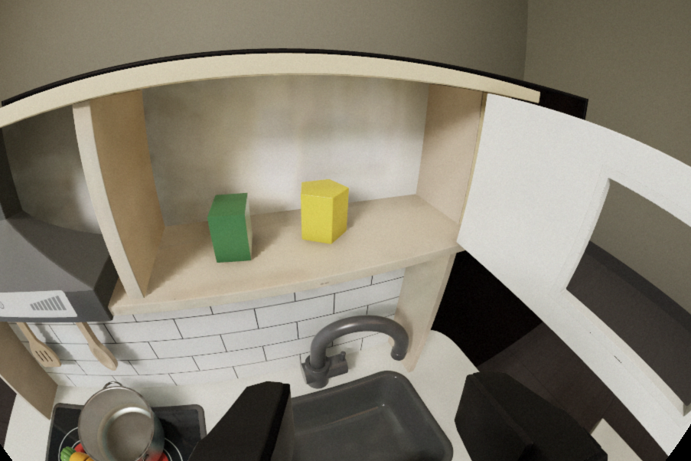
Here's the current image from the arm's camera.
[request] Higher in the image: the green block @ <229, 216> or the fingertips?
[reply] the green block @ <229, 216>
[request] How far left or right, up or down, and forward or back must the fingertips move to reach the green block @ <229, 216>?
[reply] left: 8.5 centimetres, up: 4.2 centimetres and forward: 11.3 centimetres
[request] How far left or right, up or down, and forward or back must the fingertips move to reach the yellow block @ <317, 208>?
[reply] left: 2.8 centimetres, up: 4.4 centimetres and forward: 14.5 centimetres
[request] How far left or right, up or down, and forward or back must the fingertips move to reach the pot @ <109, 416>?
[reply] left: 33.7 centimetres, down: 25.2 centimetres and forward: 13.4 centimetres
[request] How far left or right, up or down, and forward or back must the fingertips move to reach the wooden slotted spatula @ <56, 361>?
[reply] left: 39.1 centimetres, down: 16.0 centimetres and forward: 11.9 centimetres
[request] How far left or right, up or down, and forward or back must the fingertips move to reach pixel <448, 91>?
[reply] right: 9.2 centimetres, up: 15.1 centimetres and forward: 18.7 centimetres
